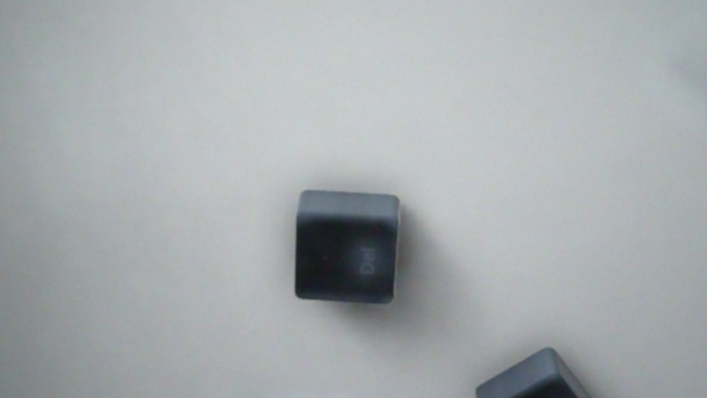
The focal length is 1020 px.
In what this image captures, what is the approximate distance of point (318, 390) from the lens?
0.589 ft

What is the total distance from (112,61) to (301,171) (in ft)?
0.110

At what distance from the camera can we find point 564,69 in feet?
0.503

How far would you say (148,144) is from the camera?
16.1 centimetres

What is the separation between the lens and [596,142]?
0.158 metres

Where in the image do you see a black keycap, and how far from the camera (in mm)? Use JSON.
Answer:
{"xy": [360, 256], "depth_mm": 158}

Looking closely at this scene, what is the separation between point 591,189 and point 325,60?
0.154 feet

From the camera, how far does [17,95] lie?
15.9cm

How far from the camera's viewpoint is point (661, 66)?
152mm

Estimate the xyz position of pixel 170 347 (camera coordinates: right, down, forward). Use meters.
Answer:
(-0.031, 0.025, 0.177)

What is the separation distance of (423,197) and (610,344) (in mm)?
42

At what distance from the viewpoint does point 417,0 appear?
0.150 meters

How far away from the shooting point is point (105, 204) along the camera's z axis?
0.166 m

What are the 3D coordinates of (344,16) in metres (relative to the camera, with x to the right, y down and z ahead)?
(-0.001, -0.027, 0.151)

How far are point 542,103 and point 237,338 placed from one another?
0.066 m
